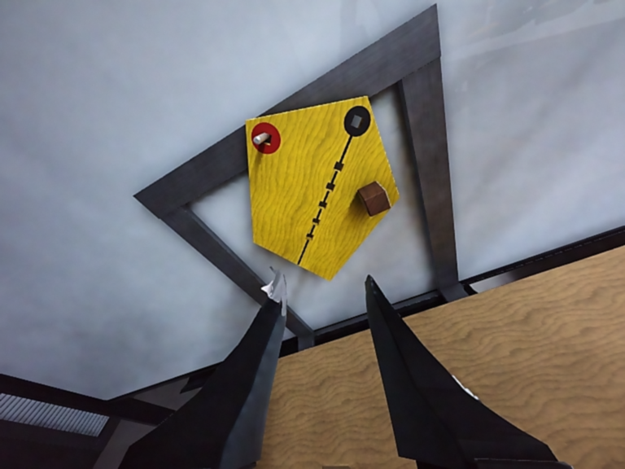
Q: The yellow pentagonal board at (302,168) from the spot at (491,135), distance?
A: ~191 mm
Q: If I drew a straight line from the spot at (579,408) to the spot at (205,243), how long would it be?
A: About 376 mm apart.
Q: Say the depth of the yellow pentagonal board at (302,168).
A: The depth is 179 mm.
